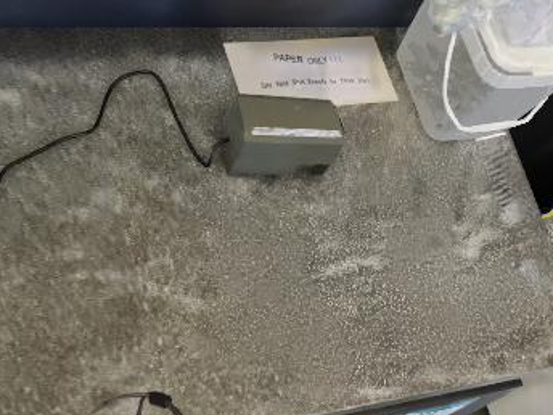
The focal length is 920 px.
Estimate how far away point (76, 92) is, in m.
1.30
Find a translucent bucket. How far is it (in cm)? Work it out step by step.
Position in the image: (446, 89)
Edges: (399, 48), (535, 113)
Size in the image = sqrt((535 - 399)**2 + (113 - 48)**2) = 151 px
True size ~ 24.8 cm
Distance from the camera = focal length * true size / size in the image = 920 * 24.8 / 151 = 151.1 cm
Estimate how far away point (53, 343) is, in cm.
114.9
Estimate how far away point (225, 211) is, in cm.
131.5
